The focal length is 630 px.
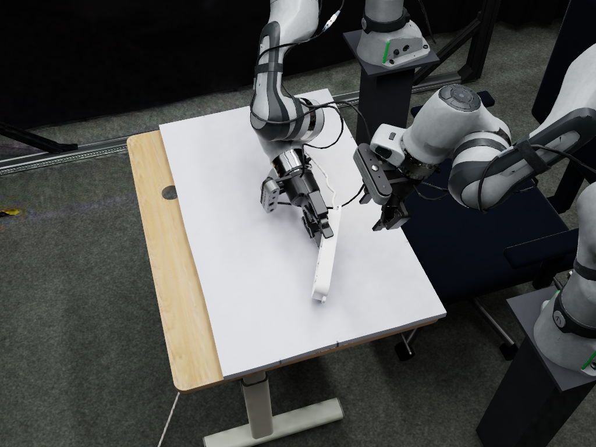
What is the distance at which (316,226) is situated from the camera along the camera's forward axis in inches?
57.65

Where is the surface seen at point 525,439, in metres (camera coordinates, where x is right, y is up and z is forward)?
(0.592, -0.561, 1.648)

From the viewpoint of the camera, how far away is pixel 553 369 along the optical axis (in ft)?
4.24

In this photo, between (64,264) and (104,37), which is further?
(104,37)

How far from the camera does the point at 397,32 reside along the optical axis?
6.157 feet

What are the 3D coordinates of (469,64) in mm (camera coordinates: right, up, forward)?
(775, 720, 2861)

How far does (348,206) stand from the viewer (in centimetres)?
158.6

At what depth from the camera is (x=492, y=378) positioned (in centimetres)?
201.6

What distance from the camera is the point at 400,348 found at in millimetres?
2035

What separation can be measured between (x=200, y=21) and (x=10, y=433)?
1.68 meters

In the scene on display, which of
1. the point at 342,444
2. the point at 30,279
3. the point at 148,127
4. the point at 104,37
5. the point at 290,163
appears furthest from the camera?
the point at 148,127

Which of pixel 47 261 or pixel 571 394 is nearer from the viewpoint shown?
pixel 571 394

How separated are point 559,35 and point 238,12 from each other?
135.5 cm

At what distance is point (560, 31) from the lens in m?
1.71

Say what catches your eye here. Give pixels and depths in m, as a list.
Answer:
- white power strip [325, 269]: 1.353 m

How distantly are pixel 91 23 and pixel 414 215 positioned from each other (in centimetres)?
148.9

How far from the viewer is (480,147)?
105.5 centimetres

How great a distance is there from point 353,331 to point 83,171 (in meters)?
1.66
